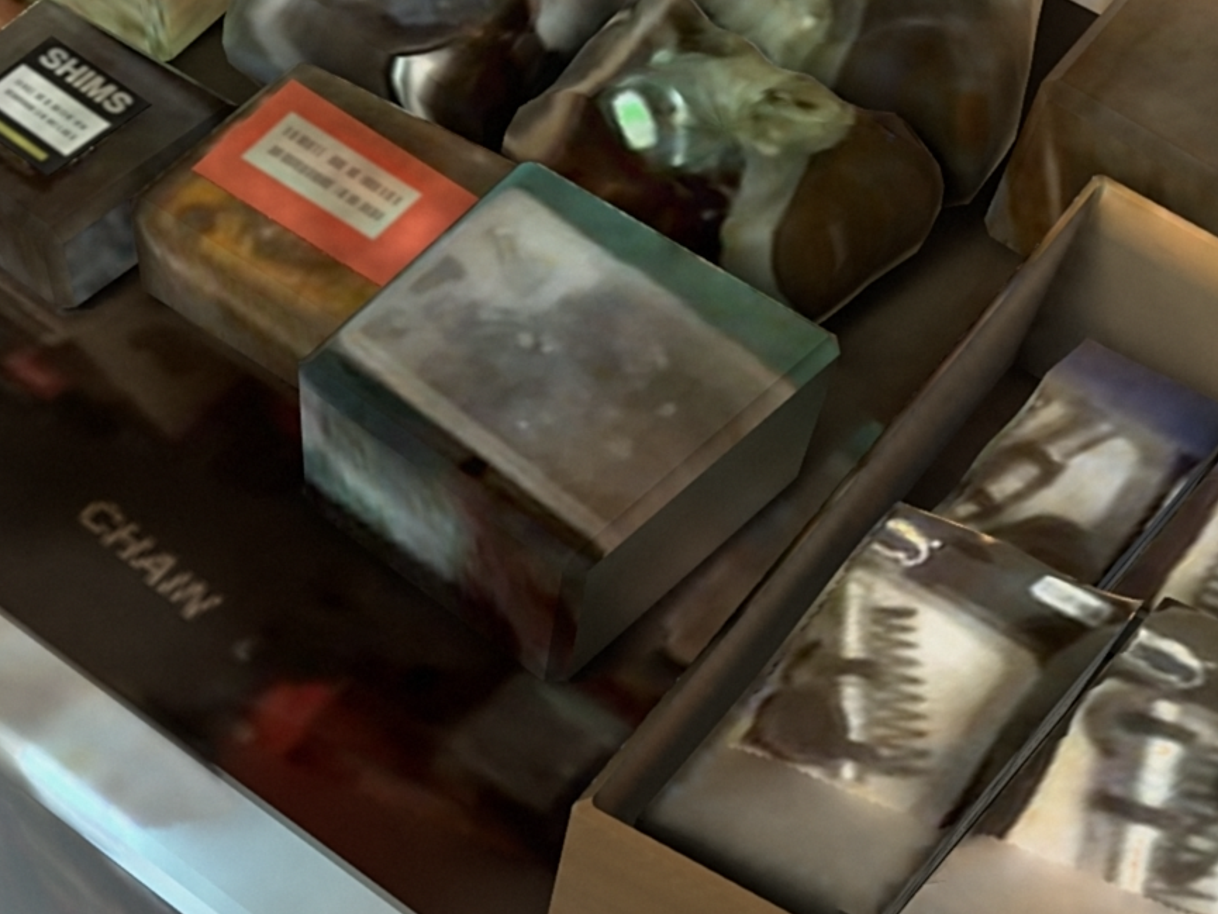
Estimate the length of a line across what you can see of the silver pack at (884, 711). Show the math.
Physical size ≈ 5.4 cm
Opposite edges: (790, 634), (986, 794)
Size in the image = √((986 - 790)² + (794 - 634)²) = 253 px
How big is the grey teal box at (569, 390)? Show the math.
Physical size ≈ 10.7 cm
Opposite edges: (421, 589), (678, 244)
Size in the image = √((678 - 421)² + (589 - 244)²) = 430 px
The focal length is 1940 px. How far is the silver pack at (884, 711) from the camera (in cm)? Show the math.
Distance from the camera = focal length · physical size / size in the image = 1940 · 5.4 / 253 = 41.4 cm
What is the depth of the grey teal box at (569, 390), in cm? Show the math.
Distance from the camera = focal length · physical size / size in the image = 1940 · 10.7 / 430 = 48.3 cm
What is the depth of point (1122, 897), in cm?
39.7
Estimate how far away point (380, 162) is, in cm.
52.3
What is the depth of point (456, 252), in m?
0.480
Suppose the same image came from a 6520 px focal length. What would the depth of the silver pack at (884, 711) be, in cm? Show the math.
Distance from the camera = focal length · physical size / size in the image = 6520 · 5.4 / 253 = 139.2 cm
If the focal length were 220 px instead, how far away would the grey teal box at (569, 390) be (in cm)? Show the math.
Distance from the camera = focal length · physical size / size in the image = 220 · 10.7 / 430 = 5.5 cm
